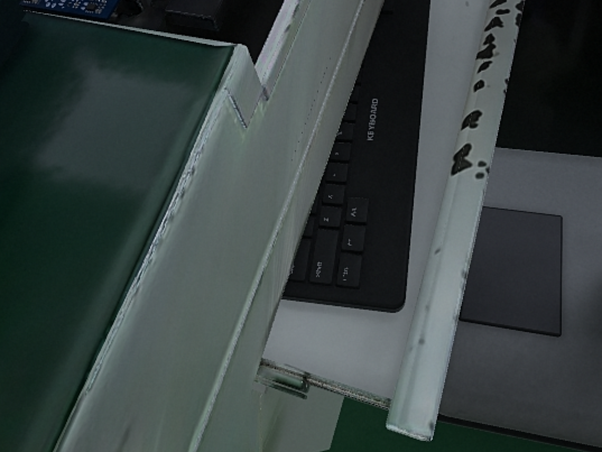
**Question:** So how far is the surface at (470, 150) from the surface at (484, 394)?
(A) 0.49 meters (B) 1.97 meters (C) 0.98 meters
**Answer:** (A)

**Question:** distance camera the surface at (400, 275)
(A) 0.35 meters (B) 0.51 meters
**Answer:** (A)

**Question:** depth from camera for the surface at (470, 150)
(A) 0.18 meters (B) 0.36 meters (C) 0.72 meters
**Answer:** (B)

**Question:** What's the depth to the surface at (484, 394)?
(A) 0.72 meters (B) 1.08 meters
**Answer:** (A)

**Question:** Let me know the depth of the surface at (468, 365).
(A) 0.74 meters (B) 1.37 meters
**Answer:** (A)

